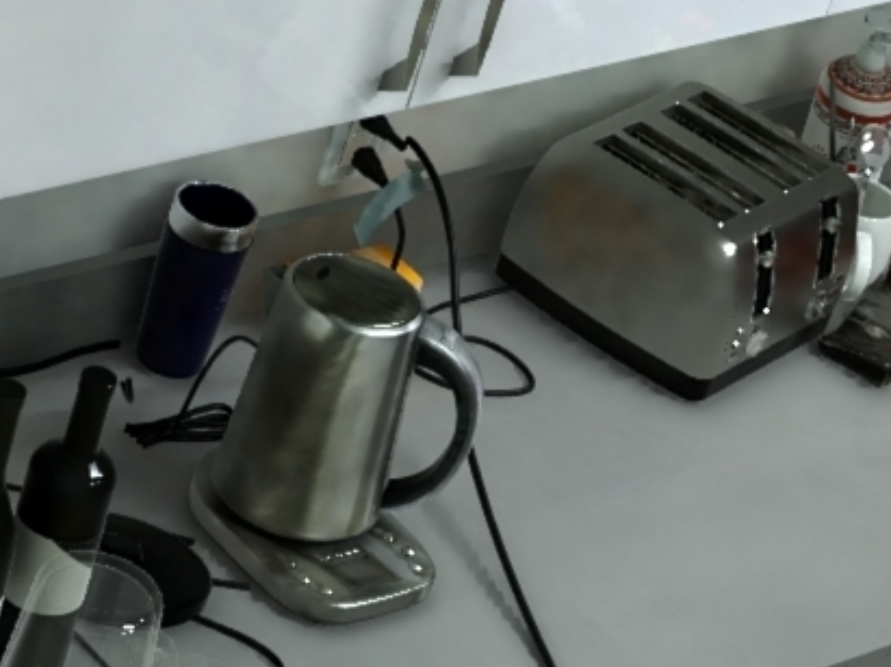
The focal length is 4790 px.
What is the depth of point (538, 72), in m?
4.124
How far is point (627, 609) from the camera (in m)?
4.411
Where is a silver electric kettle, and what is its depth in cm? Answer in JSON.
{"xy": [302, 460], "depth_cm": 425.7}
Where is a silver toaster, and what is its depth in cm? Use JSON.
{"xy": [690, 226], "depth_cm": 464.9}
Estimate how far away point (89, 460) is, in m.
3.969
